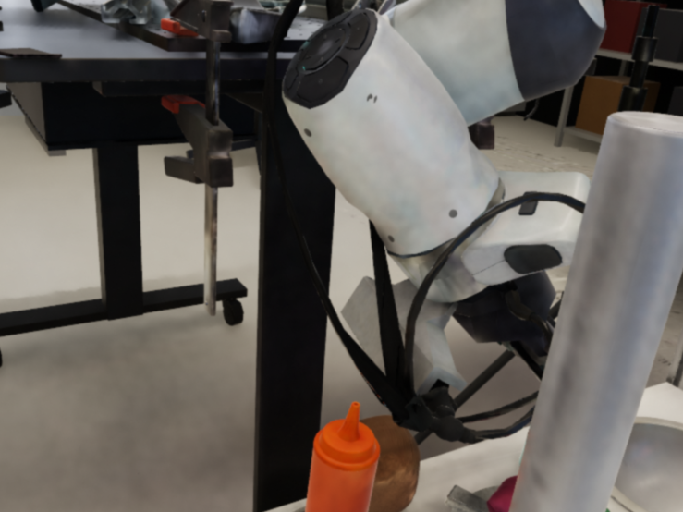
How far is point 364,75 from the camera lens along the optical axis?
1.245 ft

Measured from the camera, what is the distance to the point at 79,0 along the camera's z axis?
0.897 m

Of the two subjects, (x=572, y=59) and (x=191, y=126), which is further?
(x=191, y=126)

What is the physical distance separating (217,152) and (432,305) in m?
0.203

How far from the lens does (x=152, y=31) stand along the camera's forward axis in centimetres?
59.1

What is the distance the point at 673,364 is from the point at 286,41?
517mm

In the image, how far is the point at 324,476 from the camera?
0.357 metres

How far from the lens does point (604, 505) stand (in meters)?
0.194

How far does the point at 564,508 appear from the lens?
19.1 cm

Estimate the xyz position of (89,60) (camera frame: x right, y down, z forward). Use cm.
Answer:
(-17.8, -13.8, 49.7)

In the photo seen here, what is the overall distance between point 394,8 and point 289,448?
1.774 ft

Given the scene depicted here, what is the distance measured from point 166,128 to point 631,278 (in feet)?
3.004

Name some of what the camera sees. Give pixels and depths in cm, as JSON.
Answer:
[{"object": "orange bottle", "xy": [346, 498], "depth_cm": 35.9}]

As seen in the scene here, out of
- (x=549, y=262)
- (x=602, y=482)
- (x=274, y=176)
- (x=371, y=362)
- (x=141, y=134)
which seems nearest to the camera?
(x=602, y=482)

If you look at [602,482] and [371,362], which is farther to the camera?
[371,362]

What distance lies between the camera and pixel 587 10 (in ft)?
1.379

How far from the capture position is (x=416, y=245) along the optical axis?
0.438m

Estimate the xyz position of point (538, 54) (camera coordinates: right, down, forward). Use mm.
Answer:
(116, -120, 422)
